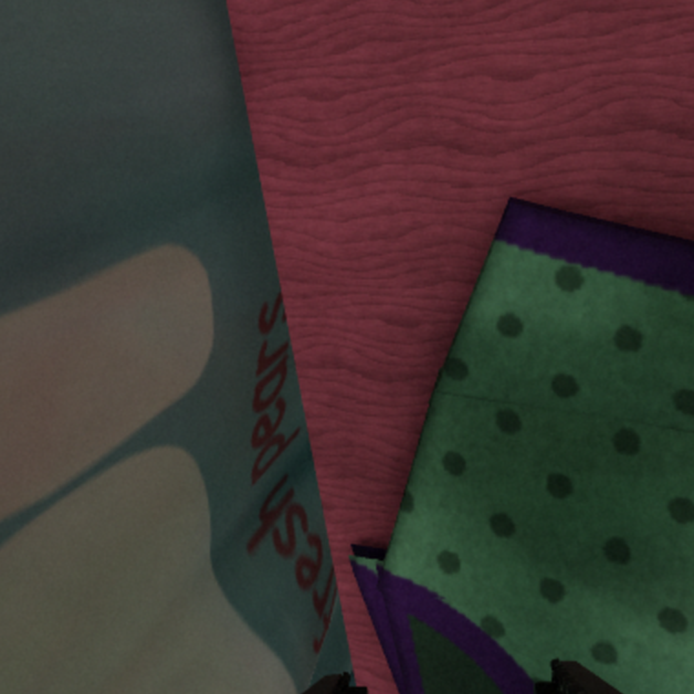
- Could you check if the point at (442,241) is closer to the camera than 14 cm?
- Nope.
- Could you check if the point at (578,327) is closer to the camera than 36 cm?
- Yep.
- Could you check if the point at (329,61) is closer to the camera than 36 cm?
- Yep.
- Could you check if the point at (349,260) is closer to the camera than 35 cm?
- Yep.
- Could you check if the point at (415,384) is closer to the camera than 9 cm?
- Nope.
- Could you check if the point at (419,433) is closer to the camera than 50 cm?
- Yep.
